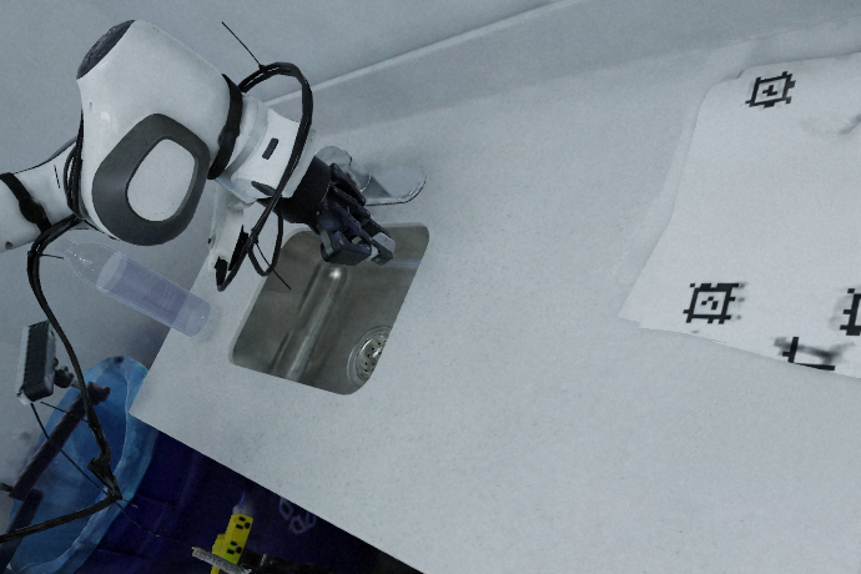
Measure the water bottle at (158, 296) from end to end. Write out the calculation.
True size ~ 28.4 cm
Opposite edges: (57, 243), (215, 326)
Size in pixels = sqrt((215 - 57)**2 + (326 - 243)**2) = 178 px
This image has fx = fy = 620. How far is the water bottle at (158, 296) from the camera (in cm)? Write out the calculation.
Depth = focal length * true size / size in pixels = 620 * 28.4 / 178 = 98.9 cm
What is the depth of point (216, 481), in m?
1.392
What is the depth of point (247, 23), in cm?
95.4
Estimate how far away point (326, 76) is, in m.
1.003
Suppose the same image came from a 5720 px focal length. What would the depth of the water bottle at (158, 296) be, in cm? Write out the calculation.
Depth = focal length * true size / size in pixels = 5720 * 28.4 / 178 = 912.6 cm
